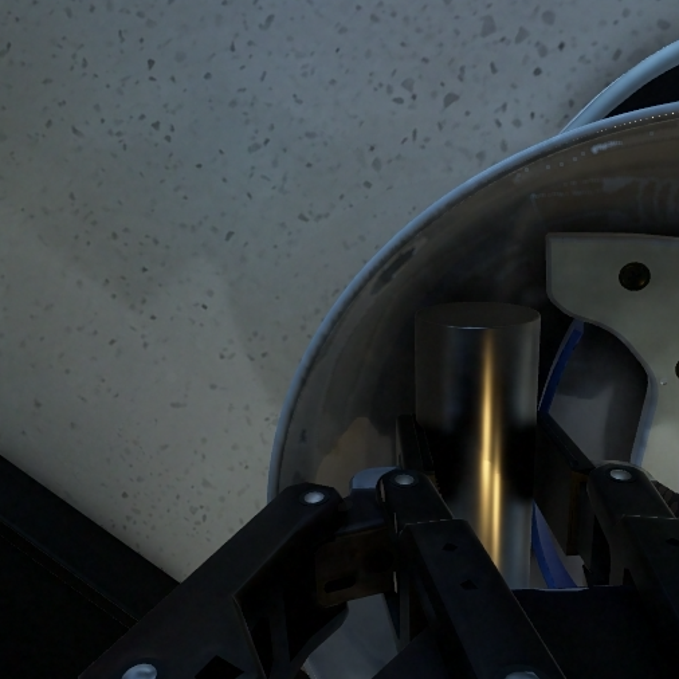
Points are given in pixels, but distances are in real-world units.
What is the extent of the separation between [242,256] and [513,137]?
0.111 metres

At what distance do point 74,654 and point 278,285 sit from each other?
0.697ft

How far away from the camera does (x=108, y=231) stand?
0.812ft

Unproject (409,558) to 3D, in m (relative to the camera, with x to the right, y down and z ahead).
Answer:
(0.011, 0.035, 0.093)

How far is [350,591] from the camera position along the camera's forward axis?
0.115 meters

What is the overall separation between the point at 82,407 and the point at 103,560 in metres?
0.071

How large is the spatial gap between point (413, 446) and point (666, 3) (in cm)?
16.1

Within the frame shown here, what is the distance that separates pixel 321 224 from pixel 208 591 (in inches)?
6.27

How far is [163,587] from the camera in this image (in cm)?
27.6

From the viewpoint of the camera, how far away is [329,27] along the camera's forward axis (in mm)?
208

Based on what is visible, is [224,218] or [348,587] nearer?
[348,587]

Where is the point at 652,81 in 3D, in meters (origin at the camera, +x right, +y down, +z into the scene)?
(0.090, -0.074, 0.168)

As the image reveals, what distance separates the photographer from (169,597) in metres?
0.089

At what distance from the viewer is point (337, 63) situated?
0.210 m

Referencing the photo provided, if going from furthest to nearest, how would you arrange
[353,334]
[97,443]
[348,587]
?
[97,443]
[353,334]
[348,587]

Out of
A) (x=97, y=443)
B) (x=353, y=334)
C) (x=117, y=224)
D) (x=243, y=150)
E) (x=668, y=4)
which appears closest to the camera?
(x=353, y=334)

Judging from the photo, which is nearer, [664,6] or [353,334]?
[353,334]

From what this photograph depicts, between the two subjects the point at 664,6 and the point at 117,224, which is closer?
the point at 664,6

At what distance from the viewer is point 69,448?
0.281 metres

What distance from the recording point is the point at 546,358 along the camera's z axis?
173mm

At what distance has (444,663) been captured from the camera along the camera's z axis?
75mm

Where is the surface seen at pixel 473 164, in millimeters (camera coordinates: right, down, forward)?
(47, -62, 208)

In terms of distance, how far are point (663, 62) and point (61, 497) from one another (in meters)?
0.303
